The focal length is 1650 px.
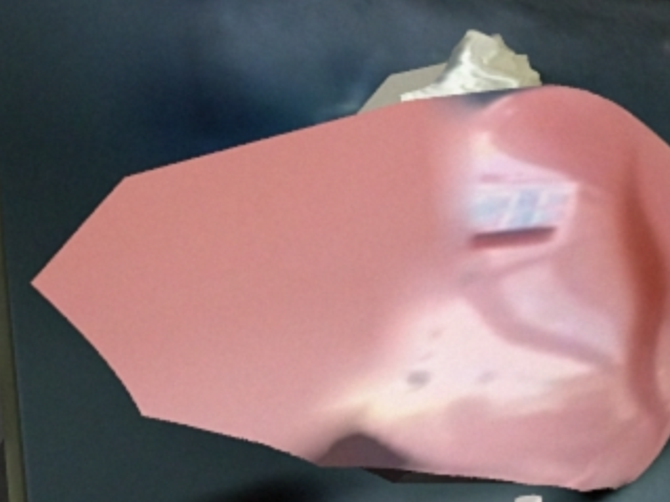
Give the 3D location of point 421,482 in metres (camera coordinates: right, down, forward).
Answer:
(0.034, 0.092, 0.653)

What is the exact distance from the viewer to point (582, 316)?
0.64 metres

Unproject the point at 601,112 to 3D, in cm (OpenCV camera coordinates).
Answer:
(11.1, -5.8, 68.3)

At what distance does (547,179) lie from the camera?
0.66 meters

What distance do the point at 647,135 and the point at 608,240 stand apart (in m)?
0.06

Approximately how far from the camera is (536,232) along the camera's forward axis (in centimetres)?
64.9

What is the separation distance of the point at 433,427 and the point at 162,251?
4.85 inches

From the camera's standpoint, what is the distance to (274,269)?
63.6 centimetres

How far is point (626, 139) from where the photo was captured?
0.68 metres

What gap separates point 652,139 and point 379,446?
17.9 cm

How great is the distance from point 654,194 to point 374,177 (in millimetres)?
115

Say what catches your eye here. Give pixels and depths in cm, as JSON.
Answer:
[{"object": "pink nail lamp", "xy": [549, 213], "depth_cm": 65.2}]

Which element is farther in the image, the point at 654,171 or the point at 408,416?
the point at 654,171

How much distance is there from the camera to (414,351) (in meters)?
0.63

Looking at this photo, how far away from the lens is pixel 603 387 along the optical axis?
64.6 centimetres

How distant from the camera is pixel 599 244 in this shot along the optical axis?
0.65m
